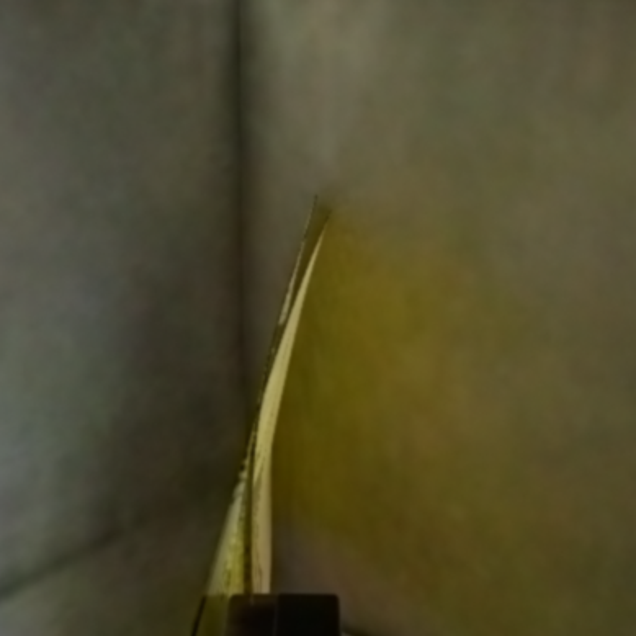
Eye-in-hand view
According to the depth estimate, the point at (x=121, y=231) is 21 cm from the camera.
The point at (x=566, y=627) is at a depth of 19 cm.
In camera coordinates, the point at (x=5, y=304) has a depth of 19 cm.
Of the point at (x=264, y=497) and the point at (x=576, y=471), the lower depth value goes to the point at (x=576, y=471).
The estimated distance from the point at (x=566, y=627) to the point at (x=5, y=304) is 14 cm.
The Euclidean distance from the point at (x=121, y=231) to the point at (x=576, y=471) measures 12 cm.
